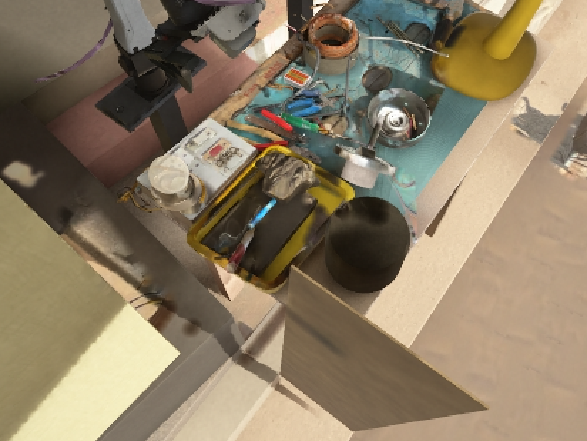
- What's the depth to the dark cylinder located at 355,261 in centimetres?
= 87.0
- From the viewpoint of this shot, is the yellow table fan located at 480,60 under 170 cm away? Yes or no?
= Yes
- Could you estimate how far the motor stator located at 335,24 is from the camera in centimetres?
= 117.3
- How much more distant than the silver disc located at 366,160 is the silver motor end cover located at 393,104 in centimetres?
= 17.2
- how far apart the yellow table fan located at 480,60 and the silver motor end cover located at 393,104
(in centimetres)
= 21.5
